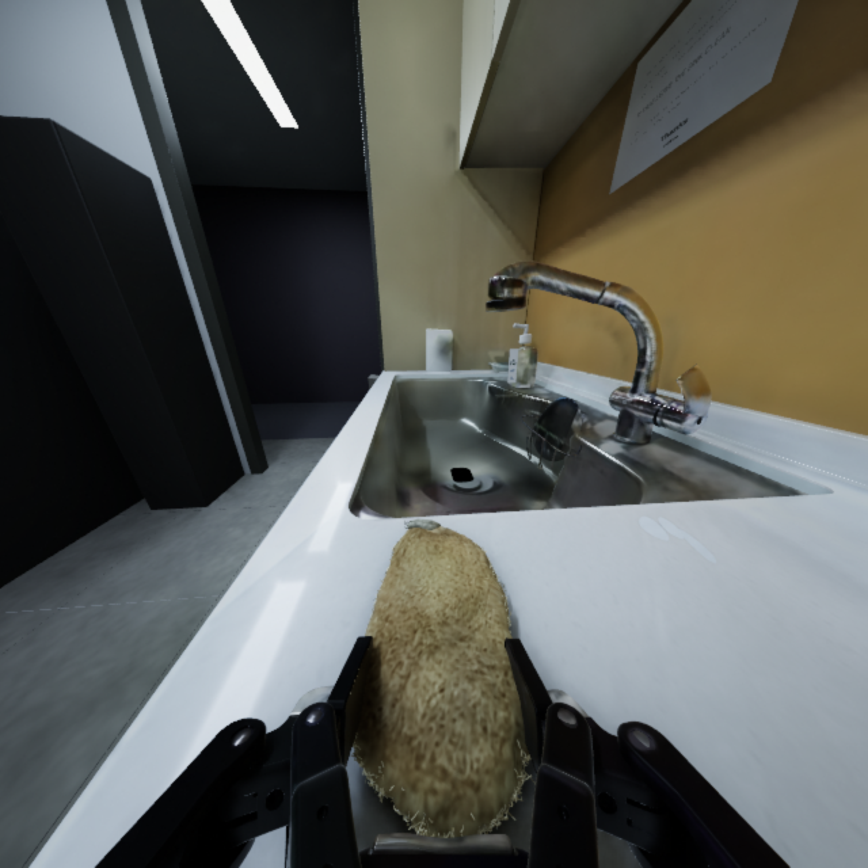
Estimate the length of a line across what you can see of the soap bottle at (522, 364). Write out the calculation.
True span: about 12.6 cm
Edges: (521, 387), (524, 347)
Span in the image = sqrt((524 - 521)^2 + (387 - 347)^2) = 40 px
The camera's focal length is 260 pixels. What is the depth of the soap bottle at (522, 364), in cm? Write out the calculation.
Depth = focal length * true span / span in the image = 260 * 12.6 / 40 = 81.9 cm
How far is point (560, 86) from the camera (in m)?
0.597
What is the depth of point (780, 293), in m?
0.343
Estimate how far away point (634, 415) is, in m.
0.414
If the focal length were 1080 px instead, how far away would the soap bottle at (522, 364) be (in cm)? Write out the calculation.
Depth = focal length * true span / span in the image = 1080 * 12.6 / 40 = 340.2 cm
